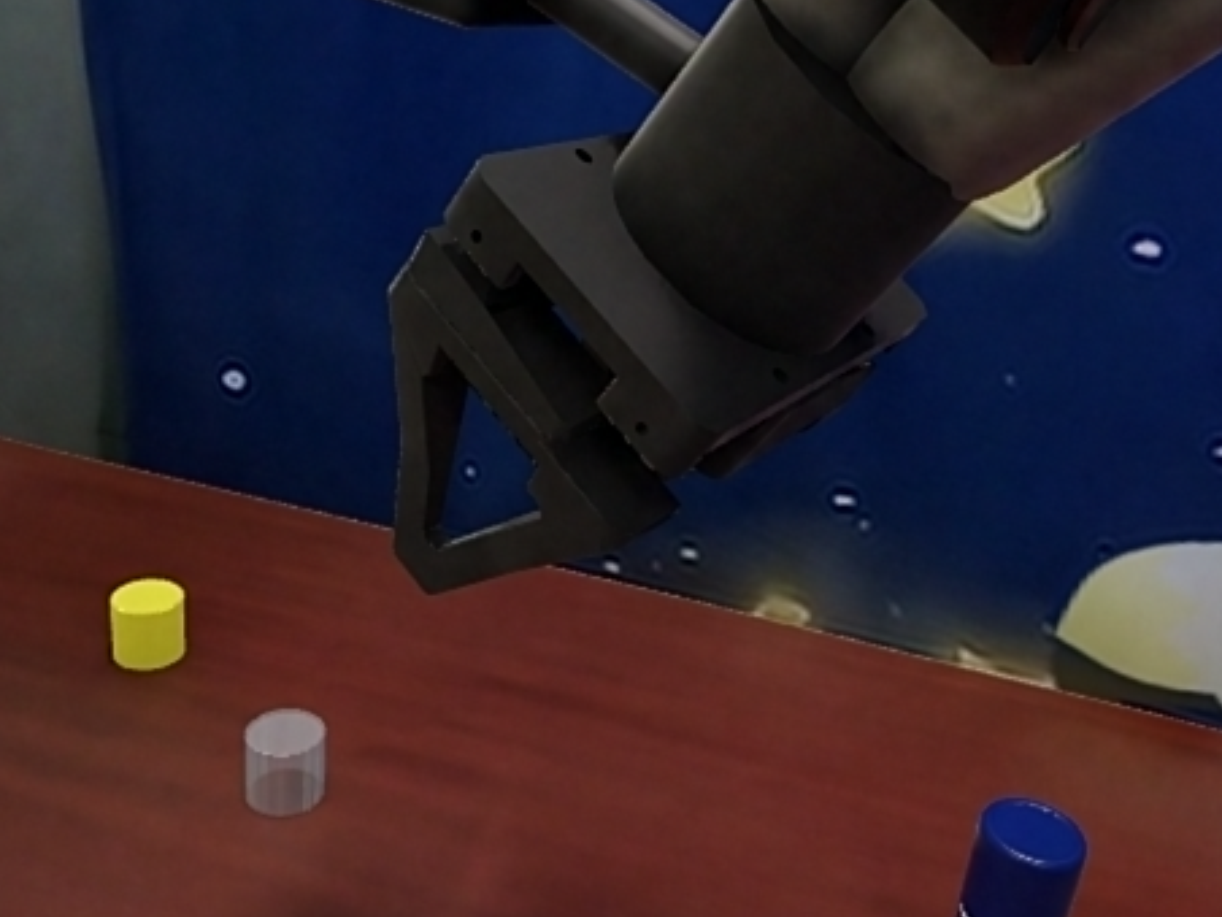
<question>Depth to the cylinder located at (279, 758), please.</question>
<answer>39.6 centimeters from the camera.</answer>
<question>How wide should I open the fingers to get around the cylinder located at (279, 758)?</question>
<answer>The cylinder located at (279, 758): about 2.4 centimeters.</answer>
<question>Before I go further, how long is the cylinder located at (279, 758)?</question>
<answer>Somewhere around 3.4 centimeters.</answer>
